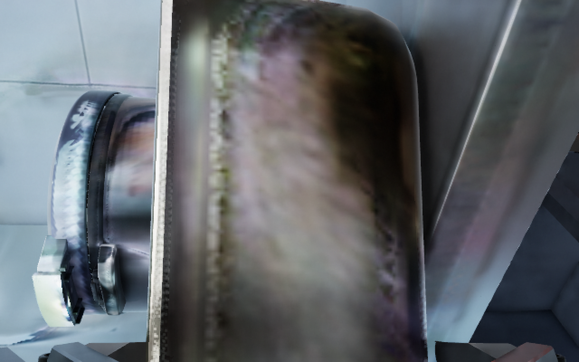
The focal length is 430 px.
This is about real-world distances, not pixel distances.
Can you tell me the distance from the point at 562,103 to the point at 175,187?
0.12m

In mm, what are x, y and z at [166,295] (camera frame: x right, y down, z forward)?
(-37, 35, 132)

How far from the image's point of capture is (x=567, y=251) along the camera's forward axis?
77.6cm

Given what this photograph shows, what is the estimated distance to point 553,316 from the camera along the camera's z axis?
846mm

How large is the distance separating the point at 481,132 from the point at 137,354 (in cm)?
12.9

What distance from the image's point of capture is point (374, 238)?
148mm

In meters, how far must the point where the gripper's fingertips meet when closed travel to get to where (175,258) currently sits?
0.07

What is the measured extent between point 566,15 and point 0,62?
1.03 meters

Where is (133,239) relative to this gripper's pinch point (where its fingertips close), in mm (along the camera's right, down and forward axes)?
(-230, 21, 458)

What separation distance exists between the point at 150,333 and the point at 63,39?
91.7 centimetres

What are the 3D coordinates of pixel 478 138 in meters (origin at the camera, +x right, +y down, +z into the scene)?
(0.060, -0.014, 0.138)

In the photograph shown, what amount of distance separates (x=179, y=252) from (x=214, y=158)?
31 millimetres

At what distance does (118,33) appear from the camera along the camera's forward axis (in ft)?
2.87

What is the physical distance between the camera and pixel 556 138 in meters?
0.14

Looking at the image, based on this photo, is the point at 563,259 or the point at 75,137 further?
the point at 563,259

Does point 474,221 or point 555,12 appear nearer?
point 555,12

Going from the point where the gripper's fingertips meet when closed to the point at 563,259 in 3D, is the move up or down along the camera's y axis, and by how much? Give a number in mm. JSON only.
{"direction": "down", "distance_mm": 78}

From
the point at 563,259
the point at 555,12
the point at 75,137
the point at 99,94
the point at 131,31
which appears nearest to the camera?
the point at 555,12

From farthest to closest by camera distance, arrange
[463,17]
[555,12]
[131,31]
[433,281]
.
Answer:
[131,31] > [433,281] > [463,17] > [555,12]

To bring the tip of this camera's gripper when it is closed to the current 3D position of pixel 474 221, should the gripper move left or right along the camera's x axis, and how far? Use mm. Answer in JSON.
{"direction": "right", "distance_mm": 65}

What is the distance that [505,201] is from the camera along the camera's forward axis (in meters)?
0.15

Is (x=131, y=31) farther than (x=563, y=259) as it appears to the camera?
Yes

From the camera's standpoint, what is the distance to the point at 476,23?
0.438 feet

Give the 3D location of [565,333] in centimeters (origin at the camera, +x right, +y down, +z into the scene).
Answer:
(51.7, 28.5, 81.4)

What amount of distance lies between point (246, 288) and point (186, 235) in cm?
2.5

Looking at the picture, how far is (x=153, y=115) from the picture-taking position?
697 millimetres

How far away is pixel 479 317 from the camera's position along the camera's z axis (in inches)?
7.55
